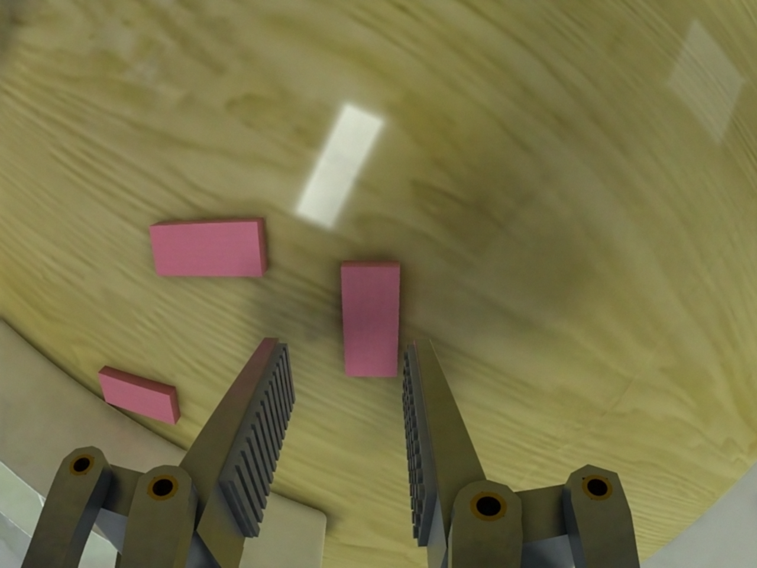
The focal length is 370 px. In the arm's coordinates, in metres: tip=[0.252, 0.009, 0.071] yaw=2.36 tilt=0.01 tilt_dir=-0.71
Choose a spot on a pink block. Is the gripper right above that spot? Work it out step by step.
Pink block: pixel (372, 306)
Where the gripper would land: (352, 333)
Error right in the picture ≈ 0.007 m
Error up in the picture ≈ 0.011 m
Picture right, in the arm's axes = (cos(yaw), sin(yaw)) = (cos(2.36), sin(2.36)) = (-0.710, 0.704)
Picture up, in the arm's axes = (-sin(yaw), cos(yaw)) = (-0.704, -0.710)
Move = error right · picture right + error up · picture up = 0.007 · (-0.710, 0.704) + 0.011 · (-0.704, -0.710) = (-0.013, -0.003) m
Target = tip + move = (0.252, 0.009) + (-0.013, -0.003) = (0.239, 0.006) m
Length of the move = √((-0.013)² + (-0.003)²) = 0.013 m
Lined up (within 0.02 m)? 0.013 < 0.02, so yes
